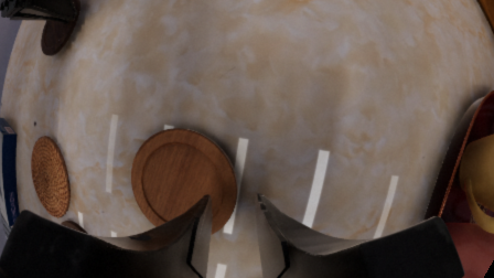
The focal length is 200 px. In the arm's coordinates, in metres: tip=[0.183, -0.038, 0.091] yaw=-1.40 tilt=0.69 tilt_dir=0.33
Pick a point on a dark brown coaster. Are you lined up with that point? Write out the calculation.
Dark brown coaster: pixel (52, 32)
Where the gripper would land if it went straight down: (237, 181)
Gap right in the picture ≈ -0.254 m
Gap up in the picture ≈ 0.170 m
Picture right, in the arm's axes = (cos(yaw), sin(yaw)) = (cos(-1.40), sin(-1.40)) = (0.170, -0.985)
Picture up, in the arm's axes = (-sin(yaw), cos(yaw)) = (0.985, 0.170)
Move = gap right × picture right + gap up × picture up = -0.254 × (0.170, -0.985) + 0.170 × (0.985, 0.170) = (0.124, 0.279) m
Goal = tip + move = (0.183, -0.038) + (0.124, 0.279) = (0.307, 0.241) m
Length of the move = √(0.124² + 0.279²) = 0.305 m
Lined up (within 0.02 m)? 0.305 ≥ 0.02, so no
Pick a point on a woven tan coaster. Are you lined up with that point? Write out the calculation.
Woven tan coaster: pixel (51, 190)
Where the gripper would land if it went straight down: (237, 181)
Gap right in the picture ≈ -0.241 m
Gap up in the picture ≈ -0.042 m
Picture right, in the arm's axes = (cos(yaw), sin(yaw)) = (cos(-1.40), sin(-1.40)) = (0.170, -0.985)
Picture up, in the arm's axes = (-sin(yaw), cos(yaw)) = (0.985, 0.170)
Move = gap right × picture right + gap up × picture up = -0.241 × (0.170, -0.985) + (-0.042) × (0.985, 0.170) = (-0.082, 0.230) m
Goal = tip + move = (0.183, -0.038) + (-0.082, 0.230) = (0.101, 0.192) m
Length of the move = √((-0.082)² + 0.230²) = 0.244 m
Lined up (within 0.02 m)? 0.244 ≥ 0.02, so no
